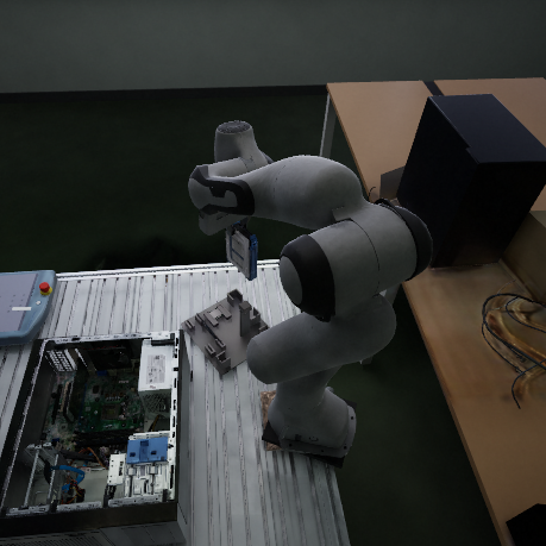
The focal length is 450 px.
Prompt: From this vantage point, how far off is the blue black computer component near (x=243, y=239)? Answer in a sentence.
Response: The camera is 111.9 cm from the blue black computer component near (x=243, y=239).

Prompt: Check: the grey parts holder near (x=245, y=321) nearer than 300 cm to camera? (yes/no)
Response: Yes

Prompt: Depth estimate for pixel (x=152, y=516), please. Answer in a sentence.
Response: It's roughly 84.2 cm from the lens.

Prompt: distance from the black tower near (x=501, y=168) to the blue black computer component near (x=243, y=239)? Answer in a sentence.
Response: That's roughly 79.8 cm.

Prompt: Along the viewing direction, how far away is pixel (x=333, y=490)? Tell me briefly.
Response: Approximately 105.2 cm.

